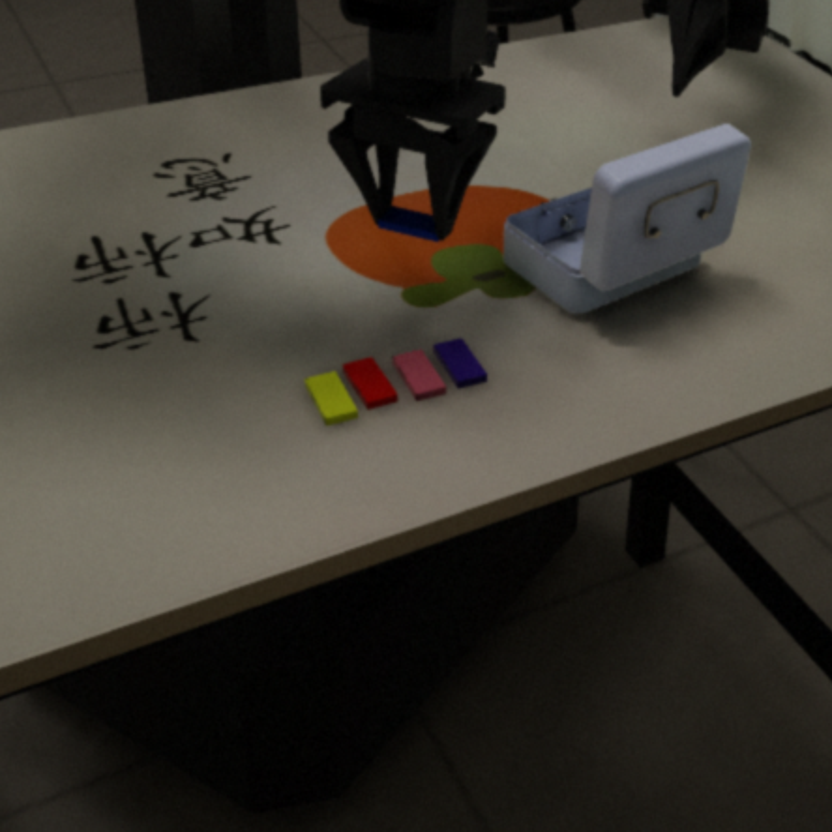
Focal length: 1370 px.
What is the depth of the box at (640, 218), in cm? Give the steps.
Real size ≈ 17.8 cm
Edge pixels: (514, 271), (743, 177)
Size in the image = √((743 − 514)² + (271 − 177)²) = 248 px
Distance = focal length × real size / size in the image = 1370 × 17.8 / 248 = 98.3 cm
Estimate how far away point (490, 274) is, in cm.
100.1
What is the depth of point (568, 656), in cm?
166.0
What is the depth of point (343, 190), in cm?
109.4
